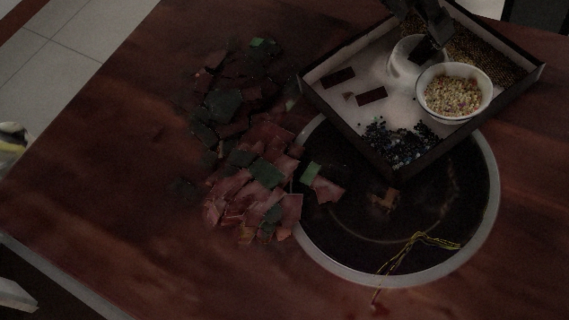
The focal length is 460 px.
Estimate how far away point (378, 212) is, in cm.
65.7
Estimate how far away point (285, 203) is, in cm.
65.8
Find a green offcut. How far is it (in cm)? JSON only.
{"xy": [267, 169], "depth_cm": 68.6}
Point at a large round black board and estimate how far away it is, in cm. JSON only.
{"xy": [329, 227], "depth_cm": 65.6}
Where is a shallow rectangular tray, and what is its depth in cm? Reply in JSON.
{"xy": [376, 47], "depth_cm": 79.7}
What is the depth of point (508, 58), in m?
0.742
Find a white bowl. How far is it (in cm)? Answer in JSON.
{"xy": [476, 72], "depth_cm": 69.2}
